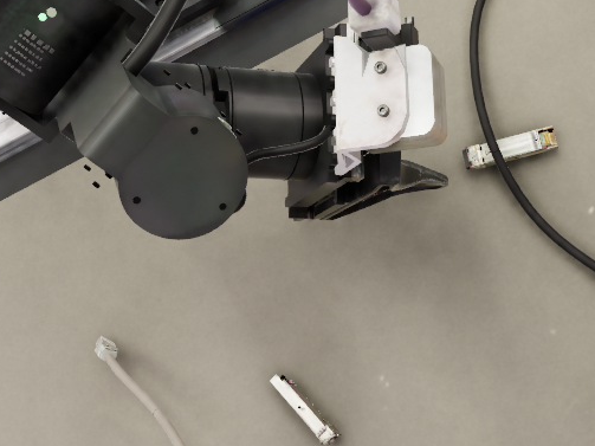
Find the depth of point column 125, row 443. 69.7 cm
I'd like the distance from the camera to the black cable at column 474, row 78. 64.0 cm
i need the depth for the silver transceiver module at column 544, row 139 62.7 cm
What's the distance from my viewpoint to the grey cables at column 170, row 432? 58.2 cm
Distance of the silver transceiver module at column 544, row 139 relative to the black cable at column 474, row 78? 5.9 cm
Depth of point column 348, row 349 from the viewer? 65.4 cm
